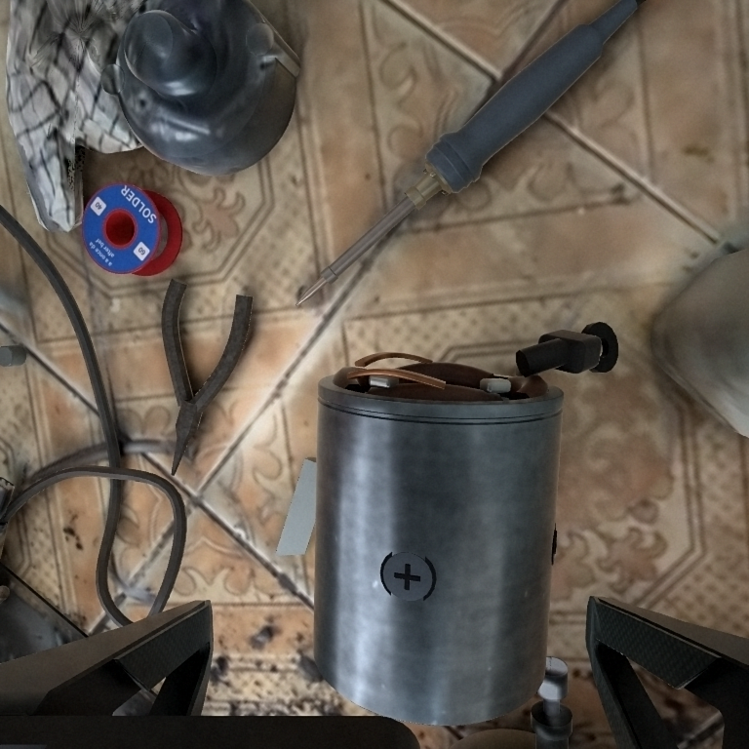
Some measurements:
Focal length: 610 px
> does the dark grey cord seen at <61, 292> fall within 400 mm of gripper tips
(Y/N)
Y.
> What lateral and vertical jog brings the TCP onto the line toward the dark grey end cap?
Left 96 mm and up 191 mm.
> What's the camera depth reading for the blue grey soldering iron seen at <549, 68>?
297 mm.
> Quick sanity check: is the grey motor housing seen at <409, 571> closer than 10 mm to the end effector tips? (Y/N)
N.
